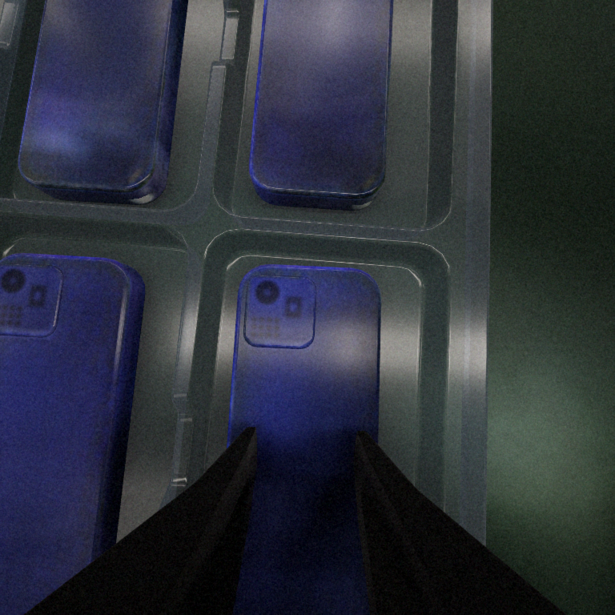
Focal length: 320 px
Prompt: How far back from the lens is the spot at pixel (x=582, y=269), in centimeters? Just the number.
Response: 13.1

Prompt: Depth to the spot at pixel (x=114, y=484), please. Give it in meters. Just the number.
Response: 0.112

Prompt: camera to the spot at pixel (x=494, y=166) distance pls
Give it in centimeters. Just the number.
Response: 13.6

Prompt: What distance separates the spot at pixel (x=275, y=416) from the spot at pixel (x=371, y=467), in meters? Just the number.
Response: 0.039

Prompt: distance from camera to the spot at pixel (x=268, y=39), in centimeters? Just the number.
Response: 12.5

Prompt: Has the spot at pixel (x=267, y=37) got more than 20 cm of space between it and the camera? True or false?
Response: false

